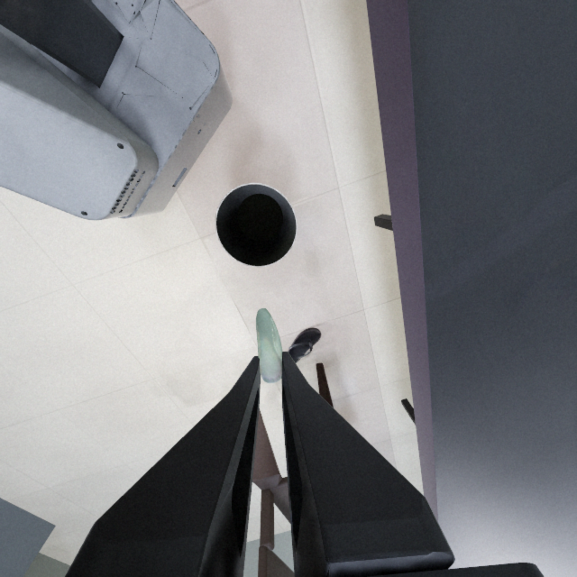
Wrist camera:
Next, the distance between the spot at (233, 507) and the dark round bin at (252, 223). [m] Roughly is fine.
=> Just about 0.88 meters.
What is the distance between the camera and the dark round bin at (252, 223)? [m] Roughly is fine.
=> That's 0.87 meters.
depth of the spot at (41, 96)
[m] Roughly is fine.
=> It's about 0.37 meters away.
Which is further into the scene, the spot at (169, 199) or the spot at (233, 507)?
=> Looks like the spot at (169, 199).
Can you measure the spot at (262, 425) to the spot at (146, 44)? [m] Roughly is fine.
=> Just about 1.35 meters.
